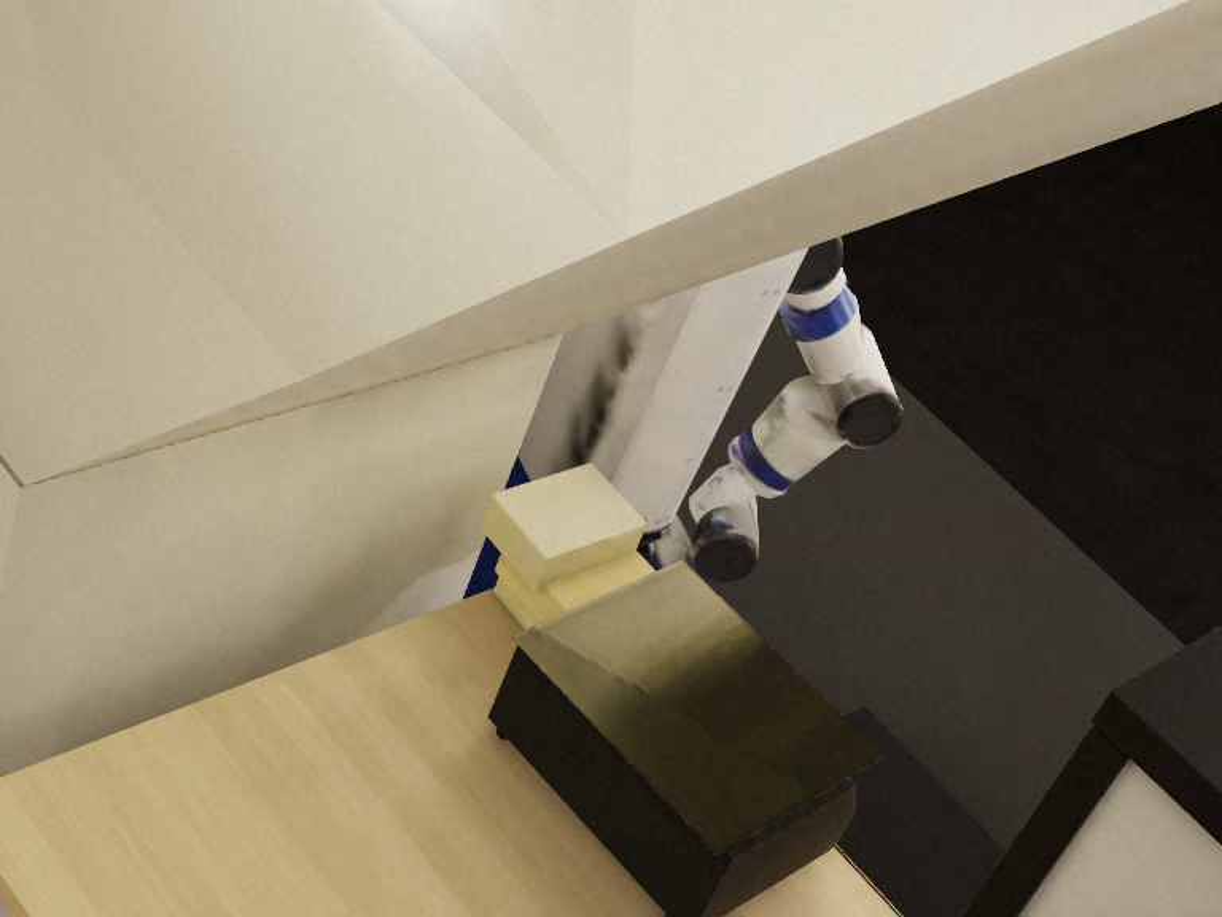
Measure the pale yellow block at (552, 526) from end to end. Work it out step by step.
True size ≈ 16.9 cm
Opposite edges: (498, 548), (625, 499)
Apparent size = √((625 - 498)² + (548 - 499)²) = 136 px
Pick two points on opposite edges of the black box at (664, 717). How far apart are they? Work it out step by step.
True size ≈ 38.4 cm
Opposite edges: (566, 611), (802, 867)
Apparent size = √((802 - 566)² + (867 - 611)²) = 348 px
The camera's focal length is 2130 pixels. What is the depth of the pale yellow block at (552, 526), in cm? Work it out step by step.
Distance = focal length · true size / apparent size = 2130 · 16.9 / 136 = 264.7 cm
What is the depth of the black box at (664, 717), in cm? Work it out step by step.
Distance = focal length · true size / apparent size = 2130 · 38.4 / 348 = 235.0 cm
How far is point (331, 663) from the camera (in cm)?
243.3
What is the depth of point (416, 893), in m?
2.228
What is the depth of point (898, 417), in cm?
313.9
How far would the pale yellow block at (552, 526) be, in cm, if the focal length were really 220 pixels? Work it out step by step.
Distance = focal length · true size / apparent size = 220 · 16.9 / 136 = 27.3 cm
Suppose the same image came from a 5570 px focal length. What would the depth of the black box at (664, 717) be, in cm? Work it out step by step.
Distance = focal length · true size / apparent size = 5570 · 38.4 / 348 = 614.6 cm
